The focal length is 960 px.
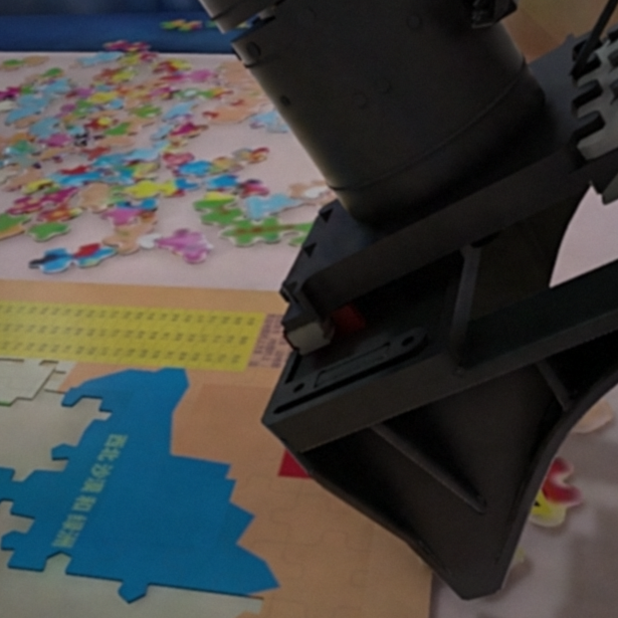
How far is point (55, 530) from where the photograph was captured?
0.972 ft

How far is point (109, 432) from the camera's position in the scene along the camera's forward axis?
13.19 inches

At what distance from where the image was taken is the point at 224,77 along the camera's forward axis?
65.9 centimetres

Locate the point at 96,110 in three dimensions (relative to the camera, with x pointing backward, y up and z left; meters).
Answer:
(-0.617, 0.130, 0.140)

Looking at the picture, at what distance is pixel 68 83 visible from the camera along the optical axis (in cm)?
66.9

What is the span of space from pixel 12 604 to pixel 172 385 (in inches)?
4.14

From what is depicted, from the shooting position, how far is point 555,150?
0.652 feet

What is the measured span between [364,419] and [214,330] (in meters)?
0.184

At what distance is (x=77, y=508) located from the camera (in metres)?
0.304

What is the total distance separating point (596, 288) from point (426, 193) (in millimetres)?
46

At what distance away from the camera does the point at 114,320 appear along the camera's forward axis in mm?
397

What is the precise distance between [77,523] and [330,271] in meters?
0.130

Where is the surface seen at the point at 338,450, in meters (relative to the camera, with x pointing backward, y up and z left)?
(-0.236, -0.034, -0.007)

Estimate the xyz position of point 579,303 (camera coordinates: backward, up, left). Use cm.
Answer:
(-19.1, 0.1, -5.3)

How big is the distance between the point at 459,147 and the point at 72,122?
0.437 m

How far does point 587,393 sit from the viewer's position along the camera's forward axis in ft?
0.646

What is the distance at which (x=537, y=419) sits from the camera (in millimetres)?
221
